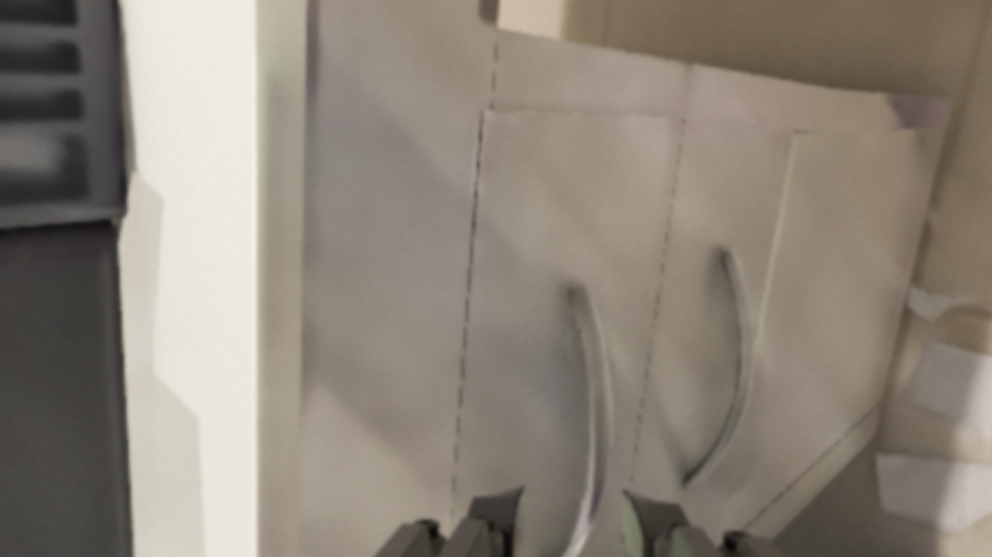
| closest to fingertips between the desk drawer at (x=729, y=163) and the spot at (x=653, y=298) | The spot at (x=653, y=298) |
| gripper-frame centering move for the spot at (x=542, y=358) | Left: 1.2 cm / up: 3.7 cm |
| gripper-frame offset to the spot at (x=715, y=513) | Right: 10.8 cm / down: 9.8 cm / forward: 28.6 cm |
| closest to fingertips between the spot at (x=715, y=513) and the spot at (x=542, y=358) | The spot at (x=542, y=358) |
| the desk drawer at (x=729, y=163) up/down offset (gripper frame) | Up: 13.6 cm |
